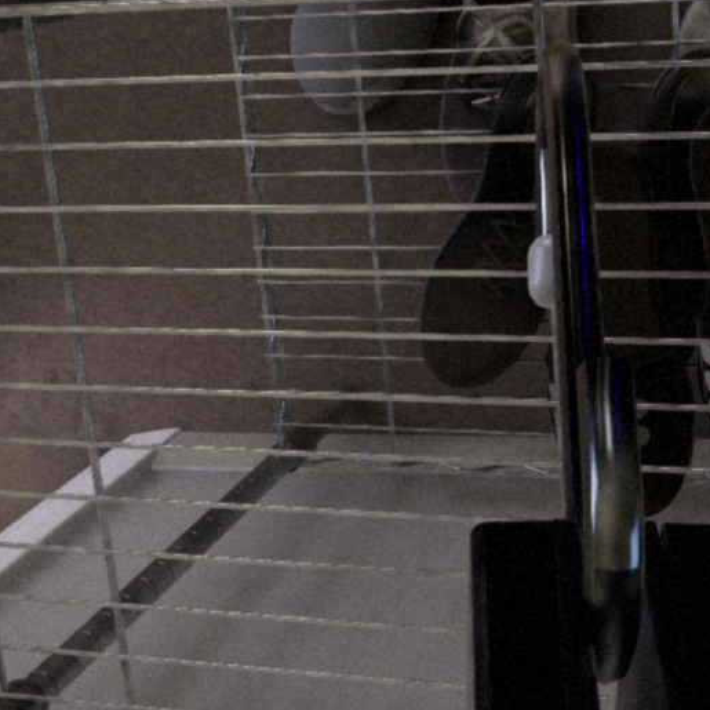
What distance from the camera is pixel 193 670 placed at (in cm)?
98.3

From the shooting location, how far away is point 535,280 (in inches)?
5.57

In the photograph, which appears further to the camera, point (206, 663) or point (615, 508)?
point (206, 663)

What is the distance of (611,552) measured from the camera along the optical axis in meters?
0.09

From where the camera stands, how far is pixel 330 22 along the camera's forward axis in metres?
1.17

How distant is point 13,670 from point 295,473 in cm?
36.4

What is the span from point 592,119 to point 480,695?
0.92 meters

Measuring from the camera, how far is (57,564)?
117.9 cm

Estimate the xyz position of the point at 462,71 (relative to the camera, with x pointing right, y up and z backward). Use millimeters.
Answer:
(46, 122, -612)

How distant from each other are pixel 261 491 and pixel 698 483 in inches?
13.38

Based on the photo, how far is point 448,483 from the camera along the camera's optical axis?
124.5 centimetres

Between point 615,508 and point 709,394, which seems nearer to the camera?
point 615,508

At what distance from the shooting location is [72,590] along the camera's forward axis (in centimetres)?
112.8

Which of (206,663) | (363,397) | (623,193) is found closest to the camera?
(363,397)

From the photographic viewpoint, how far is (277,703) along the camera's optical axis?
36.55 inches

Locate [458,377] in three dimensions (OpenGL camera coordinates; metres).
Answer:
(0.078, -0.017, -1.084)

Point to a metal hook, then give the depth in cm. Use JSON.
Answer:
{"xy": [570, 258], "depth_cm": 11.6}

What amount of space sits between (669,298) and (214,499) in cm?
46.8
